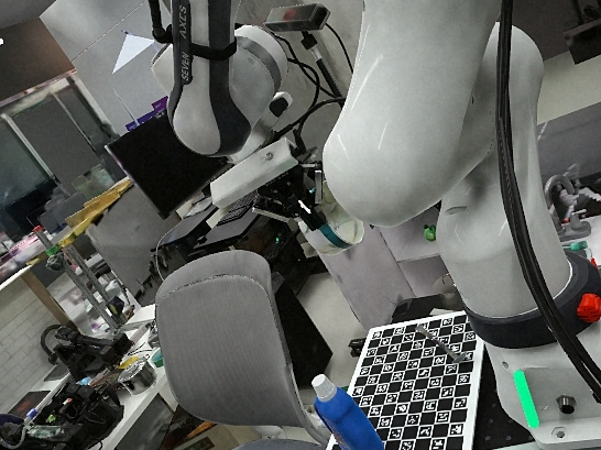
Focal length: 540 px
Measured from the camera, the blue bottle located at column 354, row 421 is 24.9 inches away.
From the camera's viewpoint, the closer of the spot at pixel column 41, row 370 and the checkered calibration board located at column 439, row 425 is the checkered calibration board located at column 439, row 425.
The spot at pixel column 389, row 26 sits 15.6 inches from the camera.
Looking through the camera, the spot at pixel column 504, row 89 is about 13.8 inches away.
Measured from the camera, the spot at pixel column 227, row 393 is 49.2 inches away.
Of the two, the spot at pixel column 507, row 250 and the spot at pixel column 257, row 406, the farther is the spot at pixel column 257, row 406.
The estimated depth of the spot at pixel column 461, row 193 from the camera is 21.0 inches.
